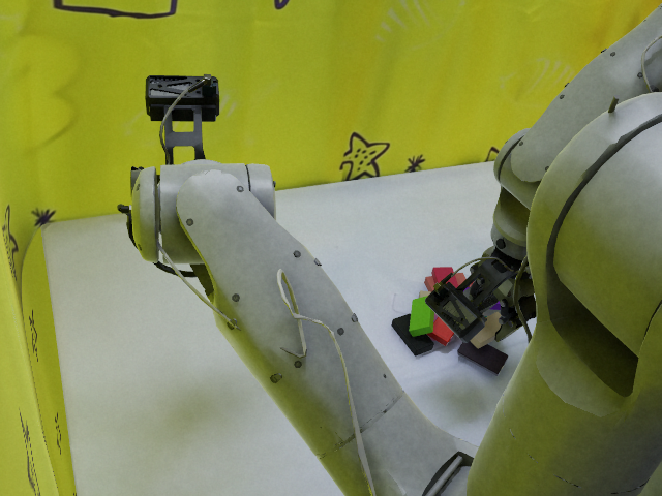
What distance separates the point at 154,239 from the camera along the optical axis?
1.737ft

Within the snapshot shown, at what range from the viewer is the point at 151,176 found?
53.6 cm

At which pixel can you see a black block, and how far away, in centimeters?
(417, 342), 97.5 centimeters

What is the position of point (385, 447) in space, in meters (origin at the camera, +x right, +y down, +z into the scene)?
(0.038, 0.138, 0.512)

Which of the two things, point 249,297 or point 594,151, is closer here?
point 594,151

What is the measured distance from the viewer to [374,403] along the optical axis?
518mm

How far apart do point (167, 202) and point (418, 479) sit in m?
0.262

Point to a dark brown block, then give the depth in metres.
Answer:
(493, 365), 0.958 metres

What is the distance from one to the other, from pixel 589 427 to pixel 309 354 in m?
0.196

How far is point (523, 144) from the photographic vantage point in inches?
30.30

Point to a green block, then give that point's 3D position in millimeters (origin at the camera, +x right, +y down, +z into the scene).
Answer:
(420, 309), at (120, 83, 994)

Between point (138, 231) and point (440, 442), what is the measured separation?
10.48 inches

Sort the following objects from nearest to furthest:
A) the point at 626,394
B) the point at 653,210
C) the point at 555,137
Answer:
the point at 653,210, the point at 626,394, the point at 555,137

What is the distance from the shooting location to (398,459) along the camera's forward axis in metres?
0.511

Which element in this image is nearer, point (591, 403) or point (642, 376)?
point (642, 376)

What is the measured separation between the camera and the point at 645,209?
12.60 inches

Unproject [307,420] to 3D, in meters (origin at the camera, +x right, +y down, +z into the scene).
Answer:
(-0.016, 0.121, 0.520)

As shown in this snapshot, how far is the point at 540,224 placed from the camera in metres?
0.365

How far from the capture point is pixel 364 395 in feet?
1.697

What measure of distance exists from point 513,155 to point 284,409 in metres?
0.395
